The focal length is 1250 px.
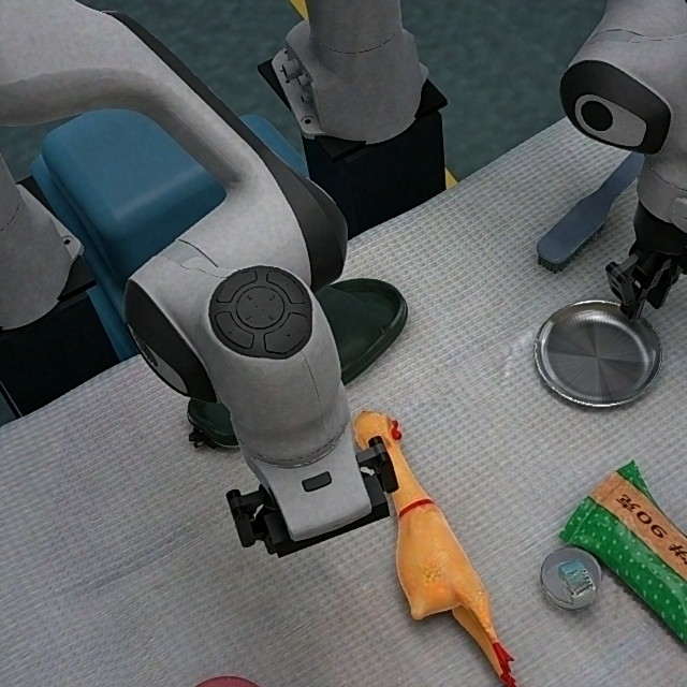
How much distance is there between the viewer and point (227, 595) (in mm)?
1262

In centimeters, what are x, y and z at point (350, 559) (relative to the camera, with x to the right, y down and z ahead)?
(0.7, 21.9, 126.9)

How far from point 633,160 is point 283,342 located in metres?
0.782

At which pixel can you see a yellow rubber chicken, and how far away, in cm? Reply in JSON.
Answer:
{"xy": [428, 541], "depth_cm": 119.2}

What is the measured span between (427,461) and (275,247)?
48.1cm

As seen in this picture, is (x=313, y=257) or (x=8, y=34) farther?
(x=313, y=257)

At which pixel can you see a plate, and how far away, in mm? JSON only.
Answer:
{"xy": [620, 351], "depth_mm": 1368}

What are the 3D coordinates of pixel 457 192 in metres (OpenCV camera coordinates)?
(0.139, -0.183, 1.518)

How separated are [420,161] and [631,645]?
2.353 feet

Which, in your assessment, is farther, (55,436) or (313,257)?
(55,436)

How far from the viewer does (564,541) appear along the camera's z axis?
1255 mm

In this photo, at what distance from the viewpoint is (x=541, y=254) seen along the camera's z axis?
4.657 ft

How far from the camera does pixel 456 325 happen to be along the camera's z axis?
141.4cm

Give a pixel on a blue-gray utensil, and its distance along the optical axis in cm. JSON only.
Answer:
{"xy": [571, 229], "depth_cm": 143.2}

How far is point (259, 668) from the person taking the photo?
3.990 ft

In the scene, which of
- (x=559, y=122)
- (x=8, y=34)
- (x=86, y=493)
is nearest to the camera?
(x=8, y=34)

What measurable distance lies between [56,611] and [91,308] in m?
0.398

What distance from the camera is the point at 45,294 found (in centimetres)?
147.3

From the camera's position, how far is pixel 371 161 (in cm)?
159.3

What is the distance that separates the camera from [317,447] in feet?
2.967
